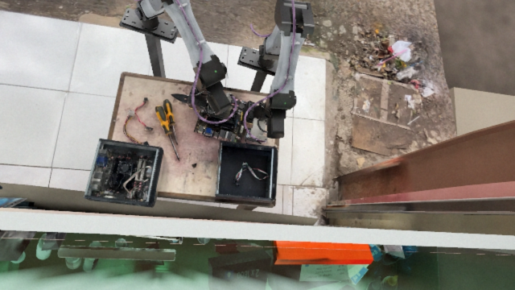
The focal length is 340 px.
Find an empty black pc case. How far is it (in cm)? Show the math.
Location: (257, 172)
Endpoints: (217, 169), (277, 174)
Apparent size = sqrt((277 - 217)**2 + (174 - 169)**2) = 60 px
Actual size ~ 20.4 cm
Distance = focal length * actual size / apparent size = 340 * 20.4 / 60 = 115.6 cm
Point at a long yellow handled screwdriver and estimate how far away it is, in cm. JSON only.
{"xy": [158, 109], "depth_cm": 117.9}
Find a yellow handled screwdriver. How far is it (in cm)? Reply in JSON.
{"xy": [167, 111], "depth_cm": 119.2}
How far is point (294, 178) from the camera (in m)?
1.91
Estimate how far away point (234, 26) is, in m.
2.15
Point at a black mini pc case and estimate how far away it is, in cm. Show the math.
Location: (109, 179)
Endpoints: (90, 168), (160, 178)
Apparent size = sqrt((160 - 90)**2 + (178 - 168)**2) = 71 px
Actual size ~ 21.3 cm
Distance = focal length * actual size / apparent size = 340 * 21.3 / 71 = 102.0 cm
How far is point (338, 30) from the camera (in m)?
2.29
